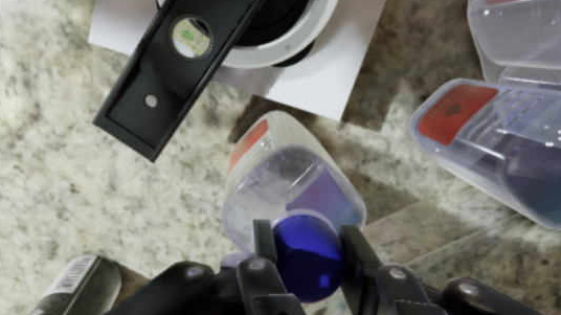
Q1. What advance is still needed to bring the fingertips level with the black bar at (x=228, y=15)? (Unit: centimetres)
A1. about 6.0 cm

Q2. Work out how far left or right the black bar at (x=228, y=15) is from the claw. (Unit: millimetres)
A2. 31 mm left

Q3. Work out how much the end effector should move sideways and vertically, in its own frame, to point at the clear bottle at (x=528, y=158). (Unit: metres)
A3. 0.116 m right, 0.026 m up

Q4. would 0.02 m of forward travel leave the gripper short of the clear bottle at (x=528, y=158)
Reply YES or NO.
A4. YES

